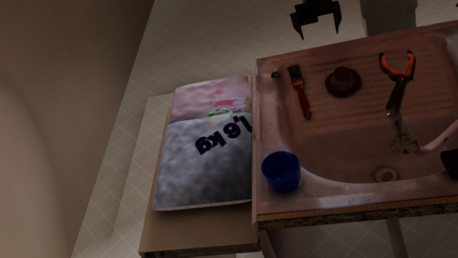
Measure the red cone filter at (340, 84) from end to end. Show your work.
Real span: about 11.0 cm
Opposite edges: (331, 94), (355, 71)
Span in the image = sqrt((355 - 331)^2 + (94 - 71)^2) = 33 px
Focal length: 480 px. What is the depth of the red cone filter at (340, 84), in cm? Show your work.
Depth = focal length * real span / span in the image = 480 * 11.0 / 33 = 160.0 cm
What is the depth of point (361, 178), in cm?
145.0
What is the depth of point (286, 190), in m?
1.196
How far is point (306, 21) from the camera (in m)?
1.402
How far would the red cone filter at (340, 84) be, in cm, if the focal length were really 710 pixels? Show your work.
Depth = focal length * real span / span in the image = 710 * 11.0 / 33 = 236.7 cm
